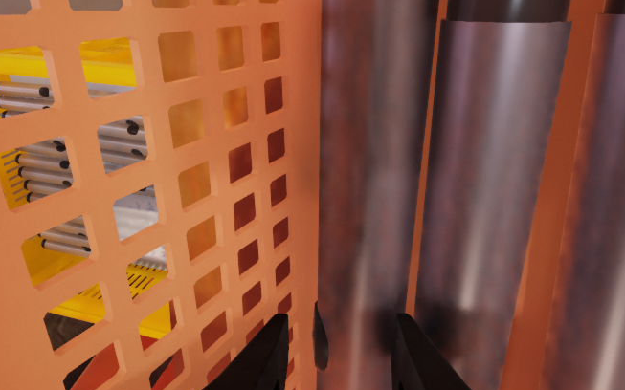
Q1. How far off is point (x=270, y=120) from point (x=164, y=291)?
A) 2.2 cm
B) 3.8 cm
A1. B) 3.8 cm

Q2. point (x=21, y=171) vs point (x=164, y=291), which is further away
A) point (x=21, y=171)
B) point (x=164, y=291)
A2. A) point (x=21, y=171)

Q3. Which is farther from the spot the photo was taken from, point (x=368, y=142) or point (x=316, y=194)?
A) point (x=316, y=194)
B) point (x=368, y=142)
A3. A) point (x=316, y=194)

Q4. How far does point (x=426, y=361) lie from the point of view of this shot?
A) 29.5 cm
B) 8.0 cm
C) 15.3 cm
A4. B) 8.0 cm

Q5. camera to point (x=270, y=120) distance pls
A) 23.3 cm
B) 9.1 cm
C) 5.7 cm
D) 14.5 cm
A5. B) 9.1 cm

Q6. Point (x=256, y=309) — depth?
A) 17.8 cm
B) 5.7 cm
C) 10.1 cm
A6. C) 10.1 cm

